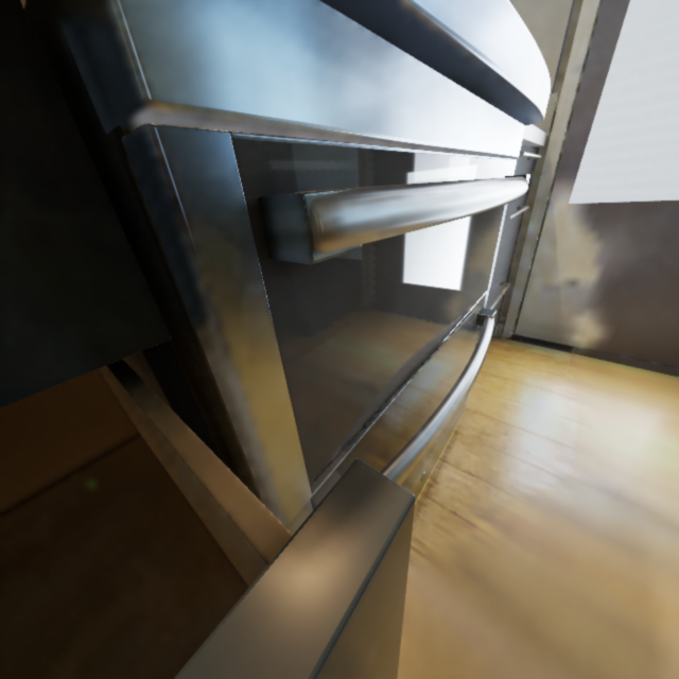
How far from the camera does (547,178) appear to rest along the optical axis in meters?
1.087

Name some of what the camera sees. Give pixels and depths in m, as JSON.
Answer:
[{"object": "oven door", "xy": [327, 337], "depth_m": 0.225}]

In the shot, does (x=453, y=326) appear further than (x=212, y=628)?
Yes

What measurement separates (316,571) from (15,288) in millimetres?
180

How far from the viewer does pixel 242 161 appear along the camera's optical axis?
0.134 meters

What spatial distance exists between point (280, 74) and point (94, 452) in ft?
1.941

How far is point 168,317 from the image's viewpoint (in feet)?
0.669

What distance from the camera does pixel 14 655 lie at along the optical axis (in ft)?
0.837

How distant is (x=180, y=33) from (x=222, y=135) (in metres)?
0.032

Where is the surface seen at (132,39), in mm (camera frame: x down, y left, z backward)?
(-104, 72, -92)

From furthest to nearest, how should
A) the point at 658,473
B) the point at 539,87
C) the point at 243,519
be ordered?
the point at 658,473 > the point at 539,87 > the point at 243,519

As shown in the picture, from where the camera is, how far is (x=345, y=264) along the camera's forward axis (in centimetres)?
21.8

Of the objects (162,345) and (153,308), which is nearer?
(153,308)

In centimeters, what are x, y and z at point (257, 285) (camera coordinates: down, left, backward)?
(-3.2, 4.9, -15.8)

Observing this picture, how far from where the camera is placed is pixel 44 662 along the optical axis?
0.249 m

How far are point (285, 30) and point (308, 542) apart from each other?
0.712ft

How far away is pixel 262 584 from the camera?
0.214ft

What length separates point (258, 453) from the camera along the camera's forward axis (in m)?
0.199
